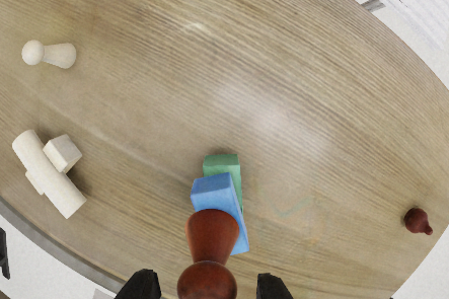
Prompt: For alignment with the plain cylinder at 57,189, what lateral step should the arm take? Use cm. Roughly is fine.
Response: left by 14

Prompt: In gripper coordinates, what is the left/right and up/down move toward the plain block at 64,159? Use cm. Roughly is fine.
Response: left by 13 and up by 4

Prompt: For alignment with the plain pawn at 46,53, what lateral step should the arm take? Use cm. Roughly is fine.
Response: left by 14

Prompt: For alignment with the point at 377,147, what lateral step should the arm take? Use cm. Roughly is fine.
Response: right by 17

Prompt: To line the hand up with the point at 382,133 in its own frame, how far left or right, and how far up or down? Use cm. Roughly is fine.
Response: right by 17 and up by 6

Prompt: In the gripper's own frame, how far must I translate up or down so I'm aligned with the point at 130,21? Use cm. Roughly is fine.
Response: up by 16

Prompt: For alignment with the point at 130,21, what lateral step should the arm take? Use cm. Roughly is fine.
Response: left by 7

